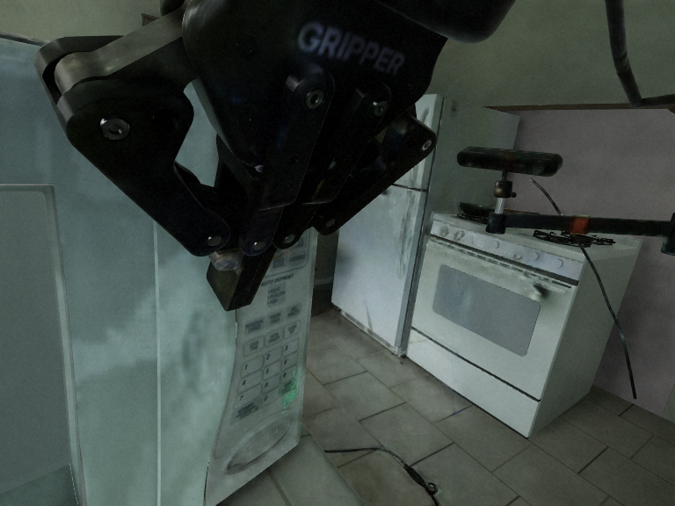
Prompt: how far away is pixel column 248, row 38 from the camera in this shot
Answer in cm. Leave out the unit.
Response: 8

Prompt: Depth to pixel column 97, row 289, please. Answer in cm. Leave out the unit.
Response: 18

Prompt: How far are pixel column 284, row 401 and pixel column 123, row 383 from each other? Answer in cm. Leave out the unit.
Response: 14

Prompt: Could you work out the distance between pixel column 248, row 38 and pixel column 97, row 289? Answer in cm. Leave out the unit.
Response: 15

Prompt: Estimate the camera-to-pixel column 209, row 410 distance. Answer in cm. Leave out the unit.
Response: 25

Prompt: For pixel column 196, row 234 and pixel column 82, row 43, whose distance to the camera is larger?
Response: pixel column 196, row 234

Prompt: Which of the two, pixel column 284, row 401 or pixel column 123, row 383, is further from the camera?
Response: pixel column 284, row 401

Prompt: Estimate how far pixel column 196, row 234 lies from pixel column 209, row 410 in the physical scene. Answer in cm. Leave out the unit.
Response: 18

